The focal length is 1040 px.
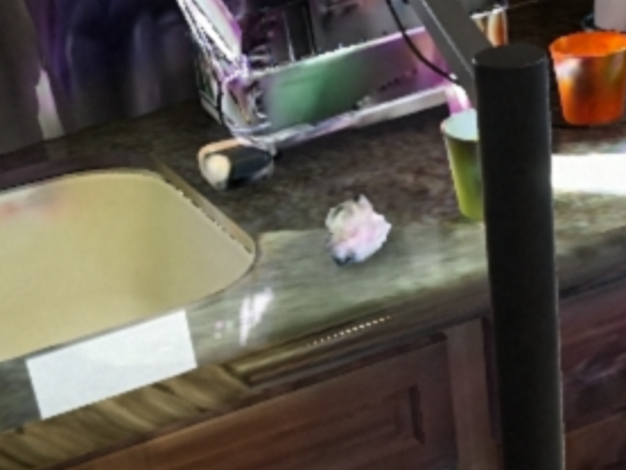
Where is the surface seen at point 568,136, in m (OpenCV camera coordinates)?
(0.264, -0.104, 1.109)

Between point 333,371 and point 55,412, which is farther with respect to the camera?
point 333,371

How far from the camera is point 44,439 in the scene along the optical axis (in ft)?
2.535

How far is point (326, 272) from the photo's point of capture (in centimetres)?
92.3

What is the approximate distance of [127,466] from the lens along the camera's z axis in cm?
83.7

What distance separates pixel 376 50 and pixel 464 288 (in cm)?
34.5

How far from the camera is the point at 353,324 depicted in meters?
0.850

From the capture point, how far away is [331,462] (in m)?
0.928

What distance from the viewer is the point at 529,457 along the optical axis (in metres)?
0.552

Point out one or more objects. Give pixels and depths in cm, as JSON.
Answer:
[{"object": "dish rack", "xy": [335, 75], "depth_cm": 111.1}, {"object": "orange cup", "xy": [609, 57], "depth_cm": 107.7}]

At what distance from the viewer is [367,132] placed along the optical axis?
3.903 ft

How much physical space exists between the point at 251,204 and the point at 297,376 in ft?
0.889

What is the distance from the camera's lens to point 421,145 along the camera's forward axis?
1.137 metres

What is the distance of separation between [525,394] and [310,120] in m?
0.630

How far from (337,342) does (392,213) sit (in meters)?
0.203

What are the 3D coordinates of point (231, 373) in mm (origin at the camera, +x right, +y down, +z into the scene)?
(-65, 108, 817)
